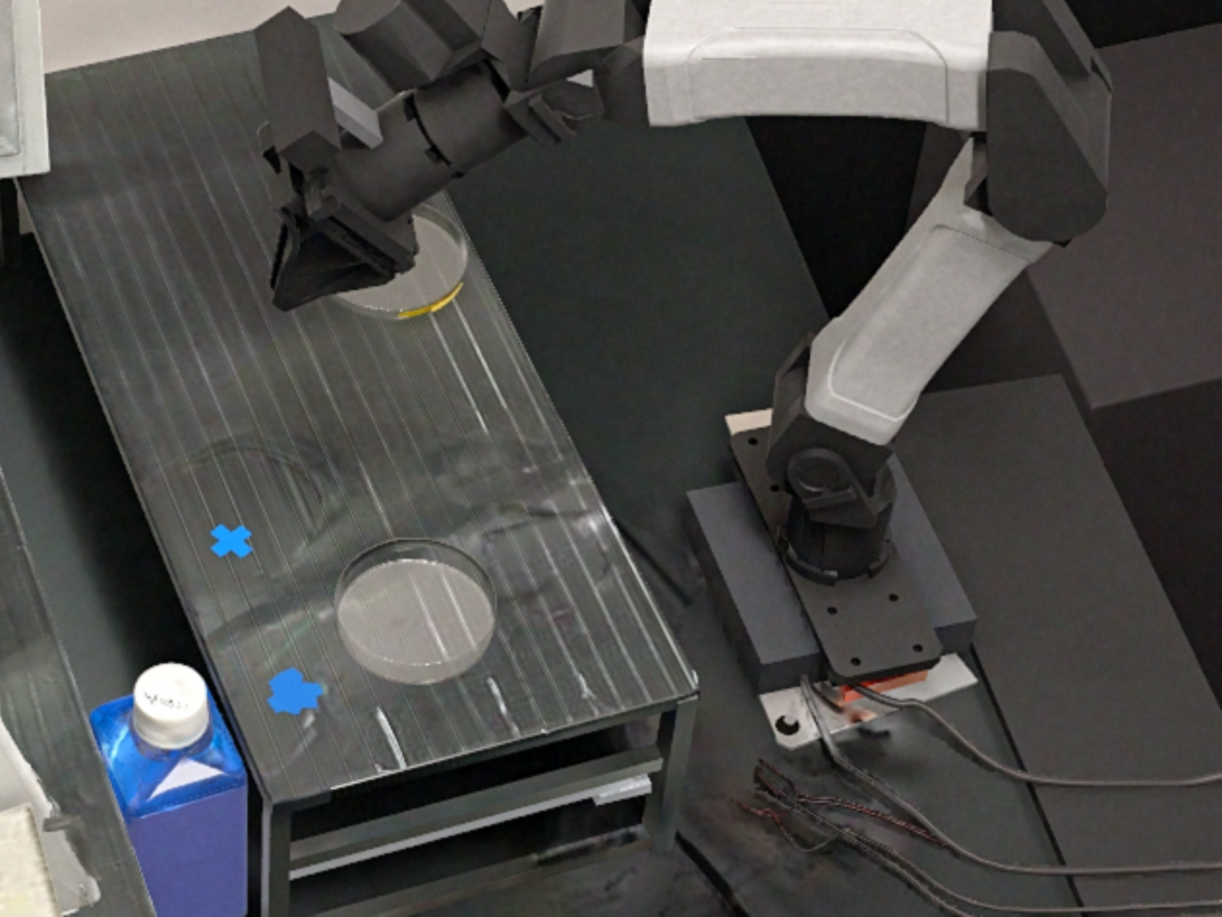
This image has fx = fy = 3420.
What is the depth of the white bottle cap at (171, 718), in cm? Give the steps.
Physical size ≈ 4.5 cm
Opposite edges: (171, 664), (171, 748)
Size in the image = 748 - 664 = 84 px
Depth = focal length · physical size / size in the image = 3420 · 4.5 / 84 = 183.2 cm
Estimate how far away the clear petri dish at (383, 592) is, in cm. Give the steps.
Physical size ≈ 9.0 cm
Opposite edges: (334, 611), (496, 611)
Size in the image = 496 - 334 = 162 px
Depth = focal length · physical size / size in the image = 3420 · 9.0 / 162 = 190.0 cm
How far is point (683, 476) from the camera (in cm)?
219.5
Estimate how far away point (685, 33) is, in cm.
179.2
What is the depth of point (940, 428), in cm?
224.2
